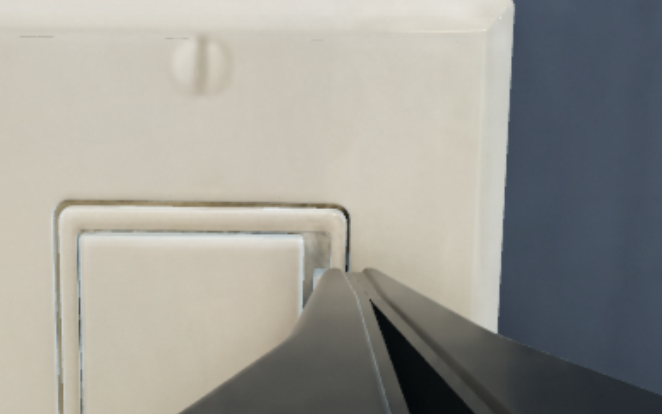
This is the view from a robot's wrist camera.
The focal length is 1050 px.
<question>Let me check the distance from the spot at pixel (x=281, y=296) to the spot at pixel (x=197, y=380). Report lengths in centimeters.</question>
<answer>1.4cm</answer>
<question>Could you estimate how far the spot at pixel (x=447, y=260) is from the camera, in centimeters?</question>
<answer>12.0cm</answer>
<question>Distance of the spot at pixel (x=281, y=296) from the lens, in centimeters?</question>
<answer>11.8cm</answer>
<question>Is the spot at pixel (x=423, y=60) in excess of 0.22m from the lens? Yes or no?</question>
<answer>no</answer>
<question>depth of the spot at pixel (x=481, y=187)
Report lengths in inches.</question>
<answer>4.7in</answer>
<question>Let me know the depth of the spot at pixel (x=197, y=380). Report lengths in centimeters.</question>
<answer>12.0cm</answer>
